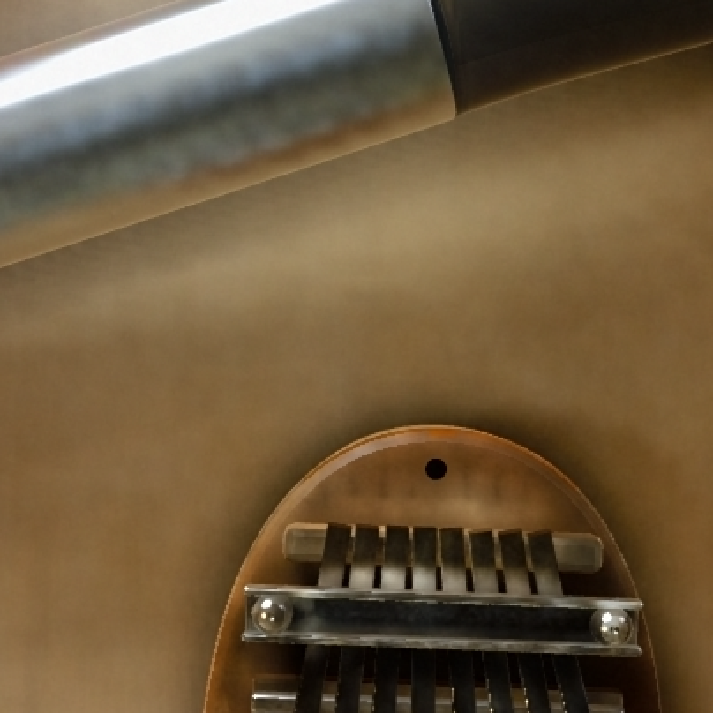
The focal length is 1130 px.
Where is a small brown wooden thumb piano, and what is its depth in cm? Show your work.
Pixel: (452, 699)
Opposite edges: (208, 676), (656, 676)
Size in the image = 656 - 208 = 448 px
Actual size ≈ 4.9 cm
Depth = focal length · actual size / size in the image = 1130 · 4.9 / 448 = 12.4 cm
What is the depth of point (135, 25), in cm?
11.1
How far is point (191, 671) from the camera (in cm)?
14.0
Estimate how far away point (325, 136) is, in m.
0.112
